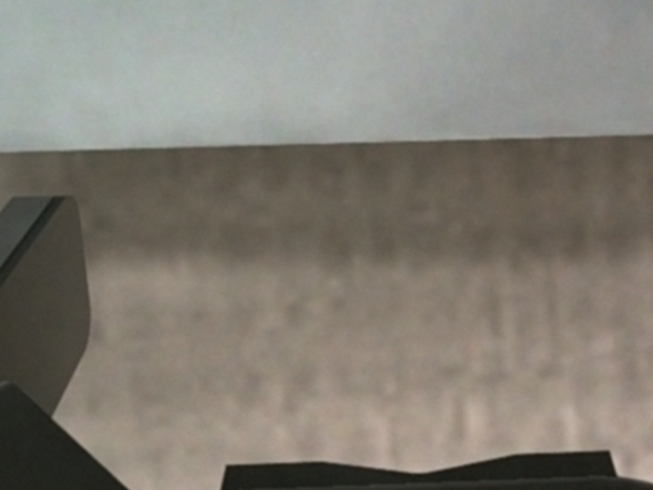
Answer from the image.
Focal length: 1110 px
Input: For a straight-on approach to the spot at (164, 462), what lateral and vertical repositioning does the gripper need first?
Output: left by 1.6 inches, down by 1.7 inches
Input: Tell me the along-axis distance from the gripper's tips to the spot at (164, 462).
Output: 0.5 inches
